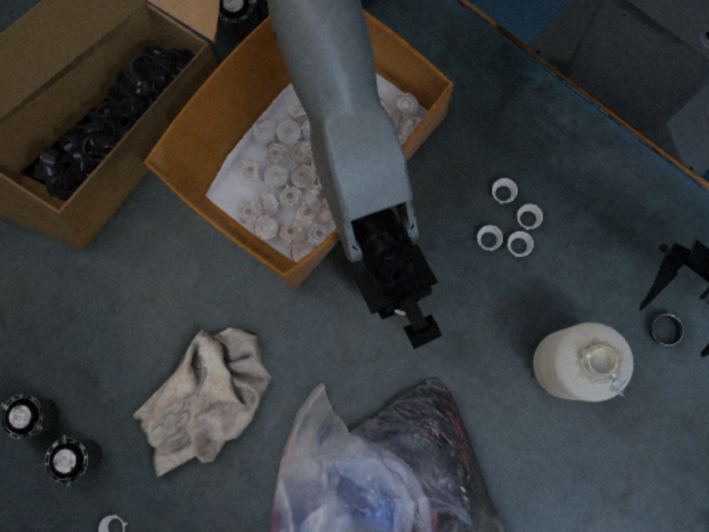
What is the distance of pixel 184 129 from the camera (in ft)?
3.481

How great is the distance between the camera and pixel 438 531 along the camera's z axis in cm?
101.2

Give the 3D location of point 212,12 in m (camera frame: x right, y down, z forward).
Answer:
(-0.205, -0.365, 1.042)

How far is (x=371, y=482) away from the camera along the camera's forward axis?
1004mm

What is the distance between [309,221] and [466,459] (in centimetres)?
42.7

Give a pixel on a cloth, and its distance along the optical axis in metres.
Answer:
(230,362), 1.111 metres

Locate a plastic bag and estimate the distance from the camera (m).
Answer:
(421, 451), 1.022 m

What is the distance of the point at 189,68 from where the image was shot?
3.455 feet

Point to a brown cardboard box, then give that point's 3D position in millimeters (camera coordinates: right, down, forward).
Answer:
[188,176], at (-256, -138, 1112)

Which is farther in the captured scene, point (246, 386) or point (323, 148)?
point (246, 386)

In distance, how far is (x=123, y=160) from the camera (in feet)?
3.554

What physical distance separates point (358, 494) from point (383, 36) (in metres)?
0.658

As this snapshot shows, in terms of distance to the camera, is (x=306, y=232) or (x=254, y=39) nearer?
(x=254, y=39)

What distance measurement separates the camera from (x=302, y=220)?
112.3 centimetres

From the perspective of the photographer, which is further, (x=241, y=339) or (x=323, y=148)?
(x=241, y=339)

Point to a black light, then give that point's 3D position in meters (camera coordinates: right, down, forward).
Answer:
[75, 462], at (-0.402, 0.282, 1.042)

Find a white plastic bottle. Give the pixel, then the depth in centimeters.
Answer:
(585,353), 88.7 centimeters

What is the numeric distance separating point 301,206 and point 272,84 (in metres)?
0.203

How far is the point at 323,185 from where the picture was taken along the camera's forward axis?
2.910ft

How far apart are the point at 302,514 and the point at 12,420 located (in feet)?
1.462

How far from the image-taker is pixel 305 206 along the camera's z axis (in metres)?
1.127

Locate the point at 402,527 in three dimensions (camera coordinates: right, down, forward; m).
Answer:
(0.067, 0.364, 1.005)
